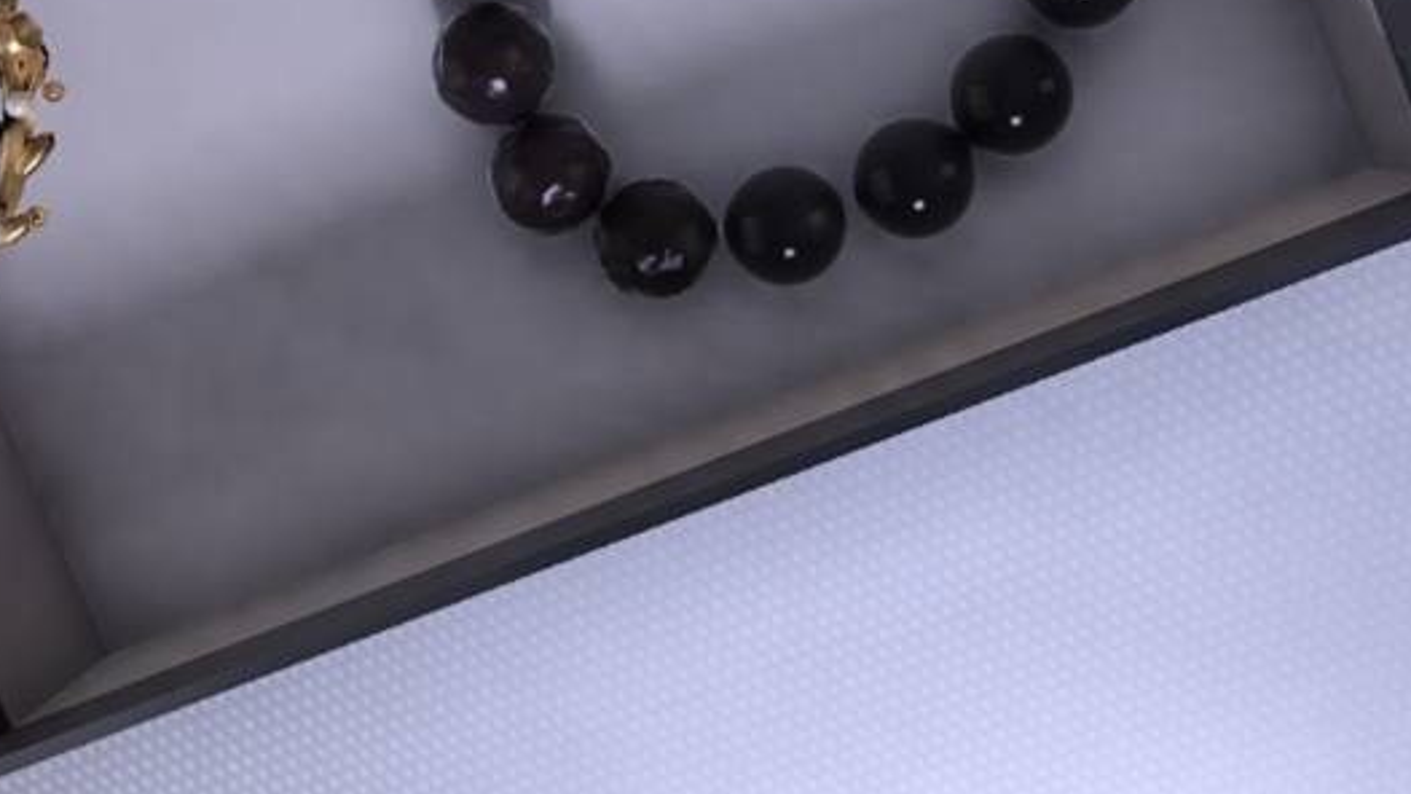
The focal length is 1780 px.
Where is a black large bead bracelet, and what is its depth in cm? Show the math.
Position in the image: (666, 213)
Edge pixels: (439, 30), (683, 294)
Apparent span = sqrt((683 - 439)^2 + (294 - 30)^2) = 359 px
Actual span: about 4.2 cm
Distance = focal length * actual span / apparent span = 1780 * 4.2 / 359 = 20.8 cm
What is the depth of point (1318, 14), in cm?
21.0
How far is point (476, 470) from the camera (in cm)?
22.7
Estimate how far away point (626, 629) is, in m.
0.231
